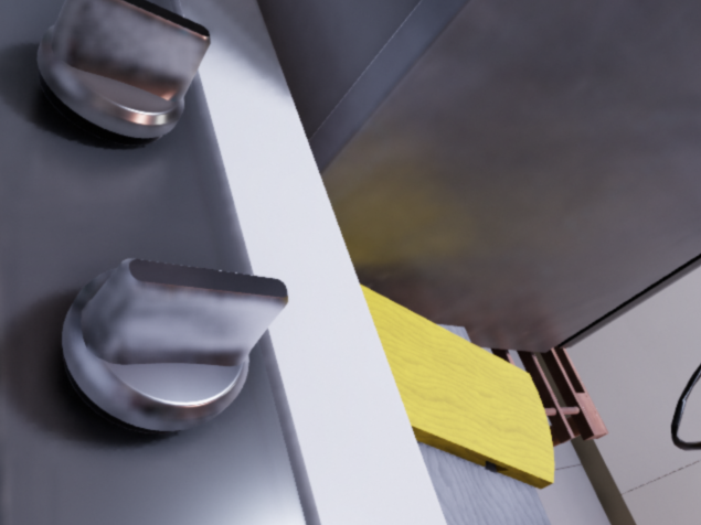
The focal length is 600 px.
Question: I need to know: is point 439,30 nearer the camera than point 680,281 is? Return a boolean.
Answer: true

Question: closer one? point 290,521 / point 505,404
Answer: point 290,521

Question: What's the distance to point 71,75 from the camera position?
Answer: 0.149 m

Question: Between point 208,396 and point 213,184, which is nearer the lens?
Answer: point 208,396

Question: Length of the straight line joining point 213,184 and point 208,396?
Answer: 0.075 m

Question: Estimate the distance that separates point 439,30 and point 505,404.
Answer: 0.246 m

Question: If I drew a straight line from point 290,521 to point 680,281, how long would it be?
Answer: 1.771 m

